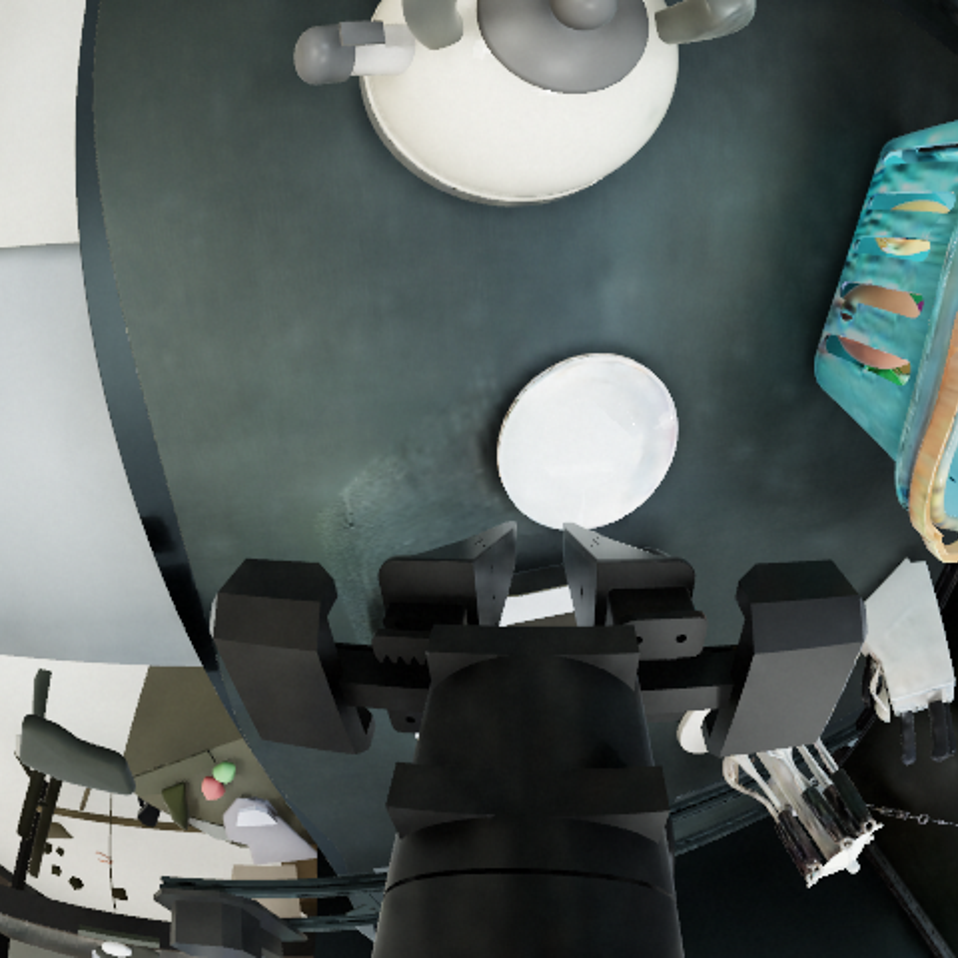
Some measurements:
The lateral move that lines the hand up with the white plate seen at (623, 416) is 4.3 centimeters right.
Along its own axes, the gripper should go toward the knife block seen at (903, 631) by 34.2 centimeters right and 19.0 centimeters down.
Measured against the claw, the point at (865, 396) lies right.
The forward distance from the fingertips along the gripper's axis to the point at (787, 392) is 10.6 centimeters.
In the eye-in-hand camera, the up/down gap between the gripper's aim and the white plate is 2.9 centimeters up.
The lateral offset of the point at (915, 76) from the gripper fingertips is 24.9 centimeters right.
